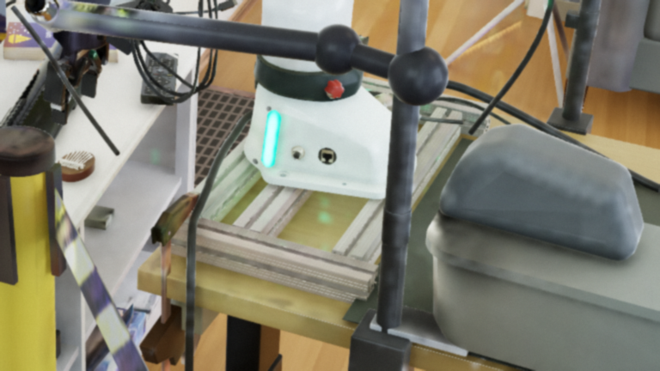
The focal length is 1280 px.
how much further back is point (375, 124) compared to point (632, 291)
I need it in metres. -> 0.33 m
how much further back is point (194, 108) compared to the dark grey rounded block at (513, 176)
I need it in metres. -> 1.12 m
how much further back is point (75, 297) compared to point (444, 66)
I need it in metres. -> 0.71 m
Work out how far point (21, 197) is from the camera's viewpoint. I need it in metres. -> 1.10 m
How far does the camera sit from point (484, 319) in metres? -> 1.33 m
